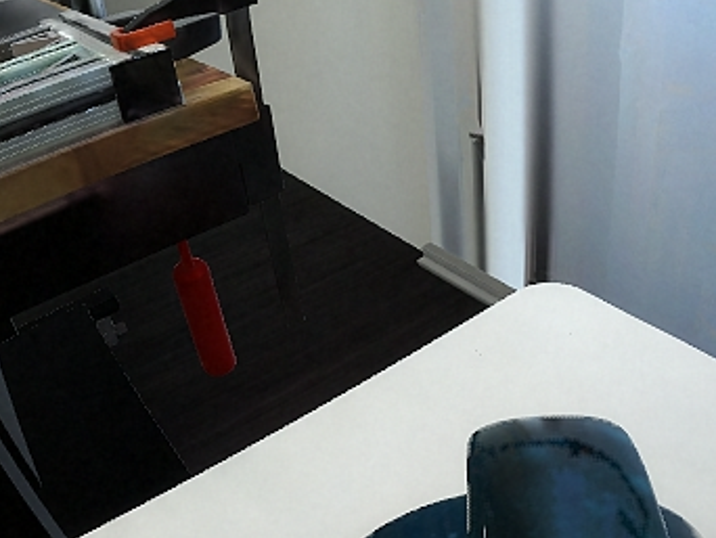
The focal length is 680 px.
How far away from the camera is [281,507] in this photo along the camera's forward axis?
24.3 cm

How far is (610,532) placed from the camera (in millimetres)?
71

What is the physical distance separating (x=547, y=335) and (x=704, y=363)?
7.4cm

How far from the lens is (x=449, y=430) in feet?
0.872

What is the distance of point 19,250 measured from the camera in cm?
38.8

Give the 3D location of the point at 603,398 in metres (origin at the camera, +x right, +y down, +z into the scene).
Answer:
(0.100, 0.055, 0.266)

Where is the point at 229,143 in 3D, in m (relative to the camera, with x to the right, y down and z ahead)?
(-0.087, -0.083, 0.447)

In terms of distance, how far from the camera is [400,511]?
23.5cm

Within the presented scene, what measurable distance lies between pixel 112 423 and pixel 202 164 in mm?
762

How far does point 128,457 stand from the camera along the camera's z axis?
996mm

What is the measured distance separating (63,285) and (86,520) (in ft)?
2.080

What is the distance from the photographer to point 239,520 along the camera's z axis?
240mm

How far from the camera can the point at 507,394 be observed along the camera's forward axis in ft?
0.910

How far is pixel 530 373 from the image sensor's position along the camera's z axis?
28.6 cm

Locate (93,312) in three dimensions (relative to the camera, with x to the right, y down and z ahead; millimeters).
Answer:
(-630, 110, 1543)

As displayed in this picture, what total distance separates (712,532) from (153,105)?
0.362 m
